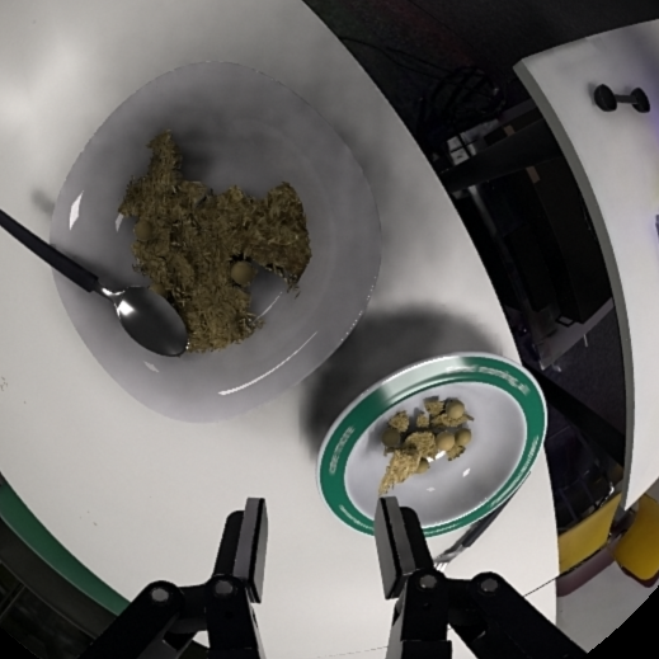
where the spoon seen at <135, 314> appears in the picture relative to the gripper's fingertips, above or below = Above
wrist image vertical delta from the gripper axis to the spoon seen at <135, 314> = 0.05 meters up
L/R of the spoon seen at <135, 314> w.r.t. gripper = Left
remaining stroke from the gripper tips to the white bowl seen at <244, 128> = 0.10 meters
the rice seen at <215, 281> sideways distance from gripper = 0.07 meters left
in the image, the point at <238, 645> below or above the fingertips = Below
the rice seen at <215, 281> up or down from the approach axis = Up
